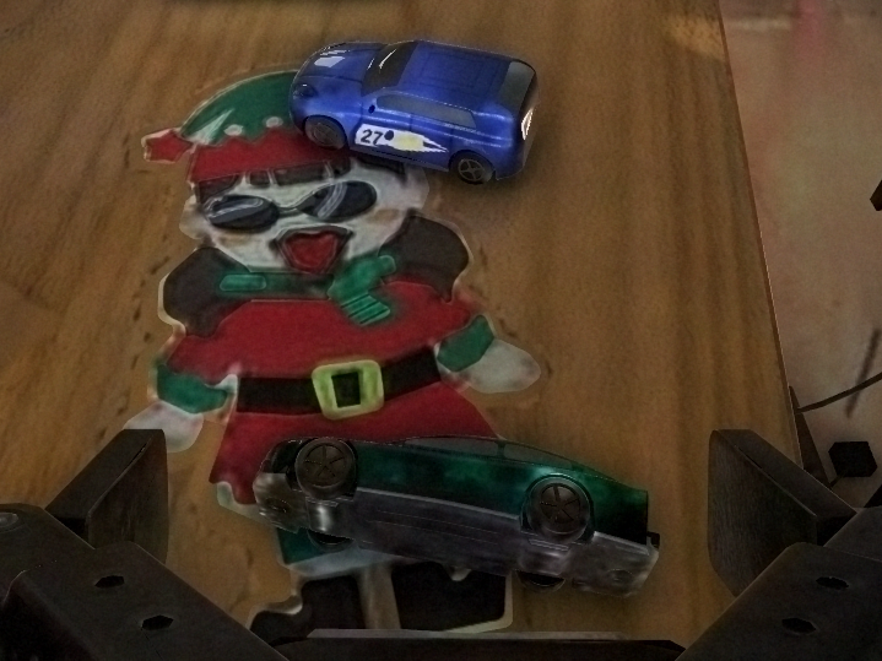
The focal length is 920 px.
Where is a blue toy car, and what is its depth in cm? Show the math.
Pixel: (374, 85)
Edges: (297, 73), (536, 131)
Span in the image = √((536 − 297)² + (131 − 73)²) = 246 px
True span ≈ 6.6 cm
Depth = focal length × true span / span in the image = 920 × 6.6 / 246 = 24.7 cm
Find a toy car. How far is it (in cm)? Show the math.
Pixel: (418, 518)
Edges: (261, 465), (659, 543)
Span in the image = √((659 − 261)² + (543 − 465)²) = 406 px
True span ≈ 6.9 cm
Depth = focal length × true span / span in the image = 920 × 6.9 / 406 = 15.6 cm
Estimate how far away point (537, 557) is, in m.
0.162
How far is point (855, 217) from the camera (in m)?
1.493
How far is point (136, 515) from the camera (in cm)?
12.9
